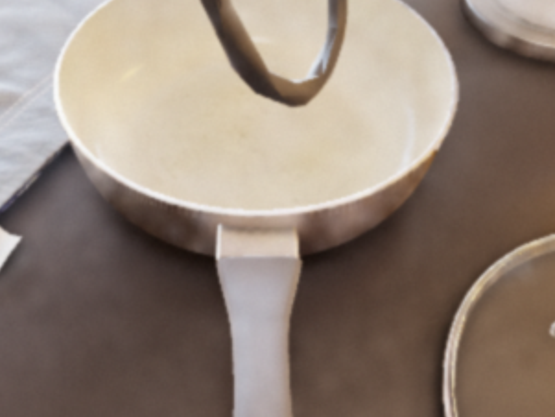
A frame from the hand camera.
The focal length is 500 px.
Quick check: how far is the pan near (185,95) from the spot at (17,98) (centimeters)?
13.8 centimeters
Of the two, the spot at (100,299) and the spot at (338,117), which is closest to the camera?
the spot at (100,299)
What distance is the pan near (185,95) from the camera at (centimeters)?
43.3 centimeters
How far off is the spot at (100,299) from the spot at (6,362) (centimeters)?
6.4 centimeters
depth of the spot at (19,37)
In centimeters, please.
48.0 centimeters
